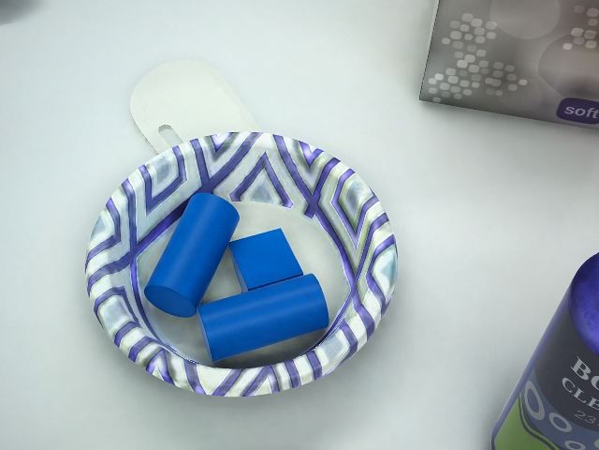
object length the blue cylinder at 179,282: 2.6 inches.
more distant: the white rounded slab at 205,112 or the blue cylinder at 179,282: The white rounded slab.
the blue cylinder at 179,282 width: 1.1 inches.
